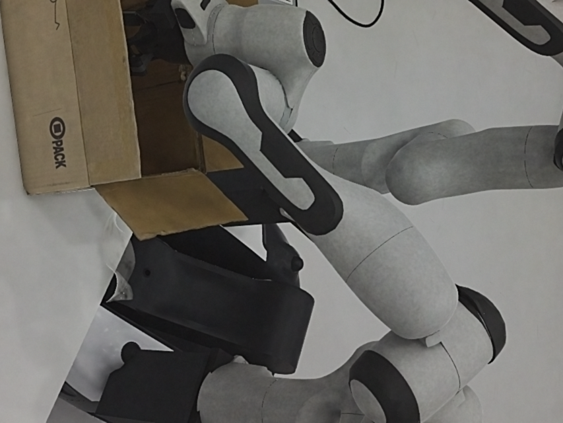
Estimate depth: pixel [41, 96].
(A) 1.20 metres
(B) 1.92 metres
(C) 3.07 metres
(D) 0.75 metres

(A) 1.20 metres

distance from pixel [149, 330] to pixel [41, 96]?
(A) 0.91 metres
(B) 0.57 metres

(A) 0.91 metres

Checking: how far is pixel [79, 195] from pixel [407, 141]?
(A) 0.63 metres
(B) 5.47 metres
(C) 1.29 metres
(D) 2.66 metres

(A) 0.63 metres

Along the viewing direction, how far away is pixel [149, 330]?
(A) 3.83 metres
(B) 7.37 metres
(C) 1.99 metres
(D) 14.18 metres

(C) 1.99 metres

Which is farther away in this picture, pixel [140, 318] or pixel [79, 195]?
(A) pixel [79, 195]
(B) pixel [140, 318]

(B) pixel [140, 318]

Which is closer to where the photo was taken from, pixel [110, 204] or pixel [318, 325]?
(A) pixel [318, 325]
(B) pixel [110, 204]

(B) pixel [110, 204]

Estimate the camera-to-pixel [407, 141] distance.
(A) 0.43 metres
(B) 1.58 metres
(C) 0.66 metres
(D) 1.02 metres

(B) 1.58 metres

